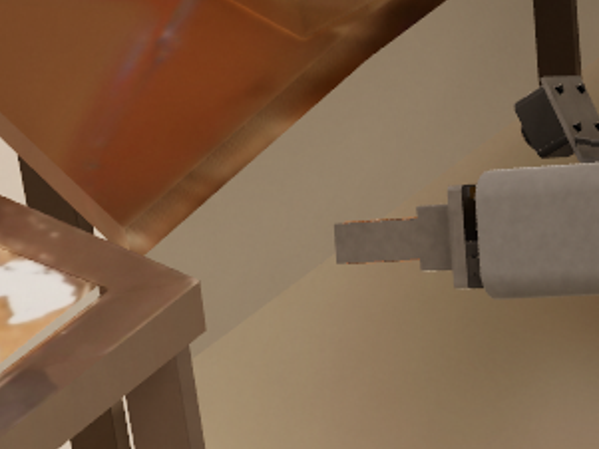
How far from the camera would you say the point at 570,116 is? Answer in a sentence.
It's 1.26 m away.
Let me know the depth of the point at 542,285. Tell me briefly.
Around 1.21 m.
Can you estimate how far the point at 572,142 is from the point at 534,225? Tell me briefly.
Around 0.06 m.
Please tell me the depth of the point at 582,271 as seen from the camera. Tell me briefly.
Around 1.19 m.
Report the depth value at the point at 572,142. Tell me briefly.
Approximately 1.26 m.
